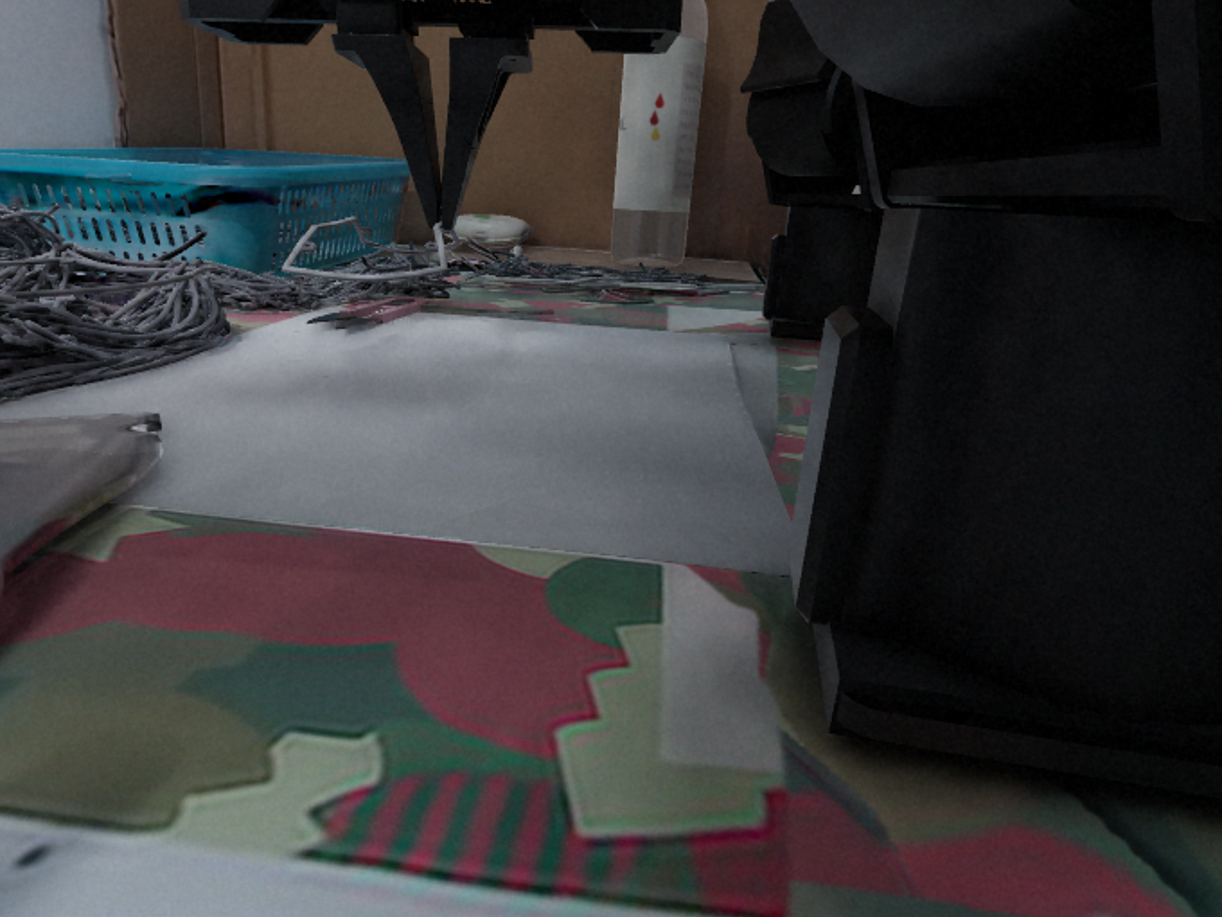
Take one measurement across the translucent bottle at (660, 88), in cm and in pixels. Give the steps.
Real size ≈ 6.1 cm
Opposite edges: (621, 85), (700, 93)
Size in pixels = sqrt((700 - 621)^2 + (93 - 85)^2) = 79 px
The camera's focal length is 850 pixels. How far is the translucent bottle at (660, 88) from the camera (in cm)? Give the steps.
Depth = focal length * real size / size in pixels = 850 * 6.1 / 79 = 65.6 cm
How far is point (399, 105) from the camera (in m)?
0.337
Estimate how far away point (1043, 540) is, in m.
0.098
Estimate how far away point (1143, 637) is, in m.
0.096
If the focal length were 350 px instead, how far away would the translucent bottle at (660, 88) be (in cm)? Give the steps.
Depth = focal length * real size / size in pixels = 350 * 6.1 / 79 = 27.0 cm
